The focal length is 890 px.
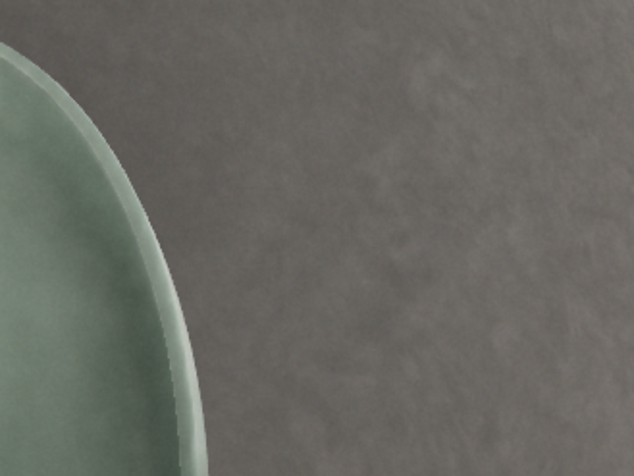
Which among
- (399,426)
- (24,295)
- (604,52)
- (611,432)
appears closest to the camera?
(24,295)

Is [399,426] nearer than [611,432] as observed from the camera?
Yes

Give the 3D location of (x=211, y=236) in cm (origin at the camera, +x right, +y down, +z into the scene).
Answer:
(-4.4, -0.1, 36.6)

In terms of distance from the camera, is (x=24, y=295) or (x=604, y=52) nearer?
(x=24, y=295)

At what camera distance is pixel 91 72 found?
1.132 feet

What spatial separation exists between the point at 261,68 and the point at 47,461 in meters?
0.282

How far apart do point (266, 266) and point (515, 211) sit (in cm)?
19.4

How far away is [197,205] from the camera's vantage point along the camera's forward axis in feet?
1.197

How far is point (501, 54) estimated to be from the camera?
552mm

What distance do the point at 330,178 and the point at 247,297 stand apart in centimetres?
8.1

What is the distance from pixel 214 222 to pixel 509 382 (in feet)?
0.639

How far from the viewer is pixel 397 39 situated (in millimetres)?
485

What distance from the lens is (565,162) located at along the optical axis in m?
0.570

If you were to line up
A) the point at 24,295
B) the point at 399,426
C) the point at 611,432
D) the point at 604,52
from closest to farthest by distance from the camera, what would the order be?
the point at 24,295 < the point at 399,426 < the point at 611,432 < the point at 604,52

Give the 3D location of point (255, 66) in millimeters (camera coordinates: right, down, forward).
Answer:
(-28, -79, 406)

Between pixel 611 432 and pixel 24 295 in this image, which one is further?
pixel 611 432

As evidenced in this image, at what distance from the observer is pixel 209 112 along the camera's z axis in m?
0.381

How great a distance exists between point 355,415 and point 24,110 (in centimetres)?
26.2

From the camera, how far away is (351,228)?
0.423 meters

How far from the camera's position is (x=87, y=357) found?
0.156 m

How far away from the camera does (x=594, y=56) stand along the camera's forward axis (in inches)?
24.95

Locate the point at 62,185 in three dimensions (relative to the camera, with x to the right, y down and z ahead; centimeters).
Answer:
(-4.8, -1.0, 16.5)

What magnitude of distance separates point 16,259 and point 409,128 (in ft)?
1.073
